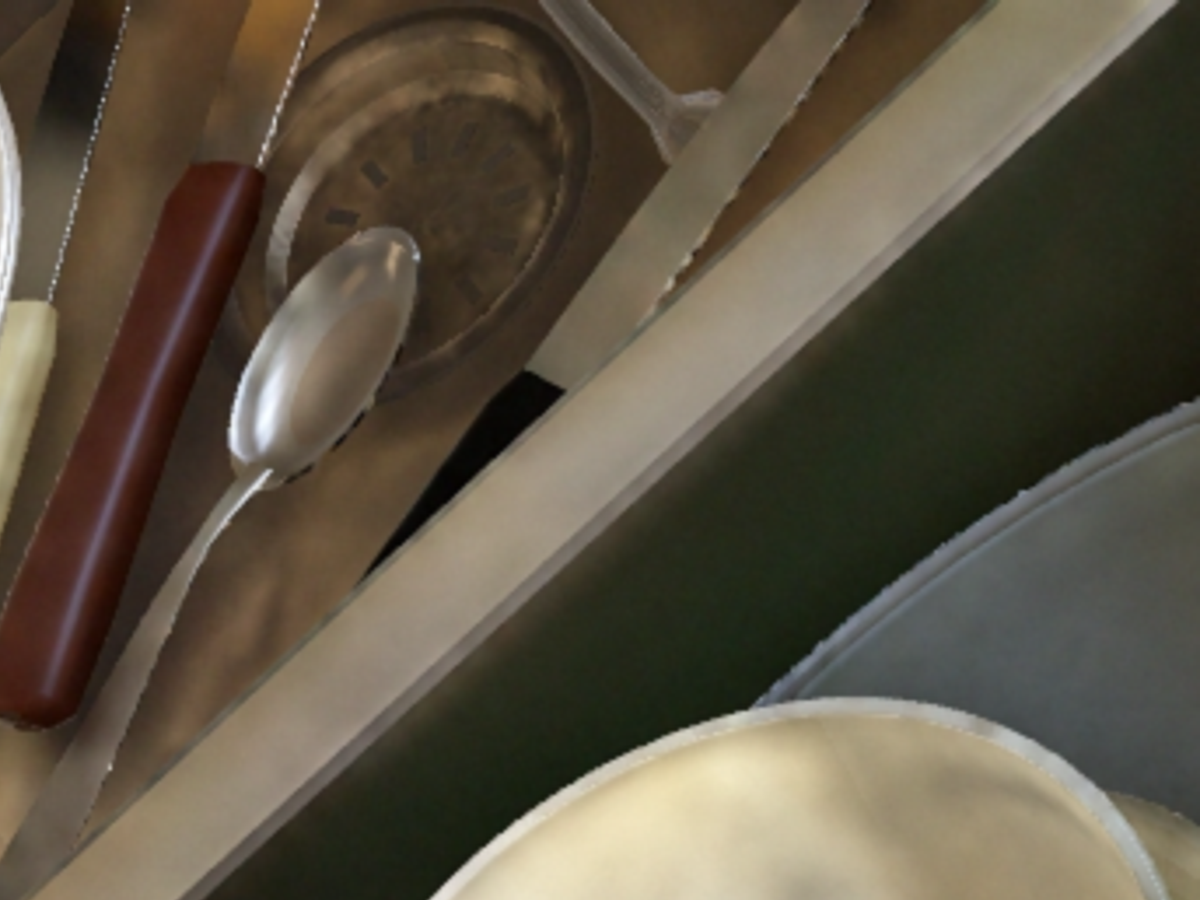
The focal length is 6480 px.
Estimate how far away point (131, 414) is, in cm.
96.9
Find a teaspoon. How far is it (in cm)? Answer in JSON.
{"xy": [344, 274], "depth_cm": 96.6}
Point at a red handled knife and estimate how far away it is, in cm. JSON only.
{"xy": [78, 569], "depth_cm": 95.9}
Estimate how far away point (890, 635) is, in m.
0.74
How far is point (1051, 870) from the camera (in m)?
0.70
